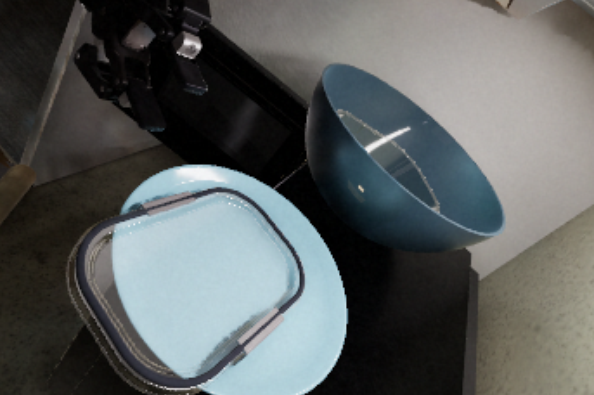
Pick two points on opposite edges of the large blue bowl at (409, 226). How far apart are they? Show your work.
Actual span ≈ 23.6 cm
Opposite edges: (313, 94), (466, 247)
Span in pixels = √((466 - 313)² + (247 - 94)²) = 216 px
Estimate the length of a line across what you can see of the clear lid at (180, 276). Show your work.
Actual span ≈ 13.4 cm
Opposite edges: (130, 211), (242, 358)
Span in pixels = √((242 - 130)² + (358 - 211)²) = 185 px
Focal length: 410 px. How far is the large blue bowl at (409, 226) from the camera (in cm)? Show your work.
Depth = focal length × actual span / span in pixels = 410 × 23.6 / 216 = 44.8 cm
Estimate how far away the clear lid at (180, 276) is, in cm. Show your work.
Depth = focal length × actual span / span in pixels = 410 × 13.4 / 185 = 29.7 cm
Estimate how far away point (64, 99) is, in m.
1.085
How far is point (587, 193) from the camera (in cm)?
62.5
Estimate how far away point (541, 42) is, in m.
0.598
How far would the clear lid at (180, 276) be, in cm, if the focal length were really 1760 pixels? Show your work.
Depth = focal length × actual span / span in pixels = 1760 × 13.4 / 185 = 127.5 cm
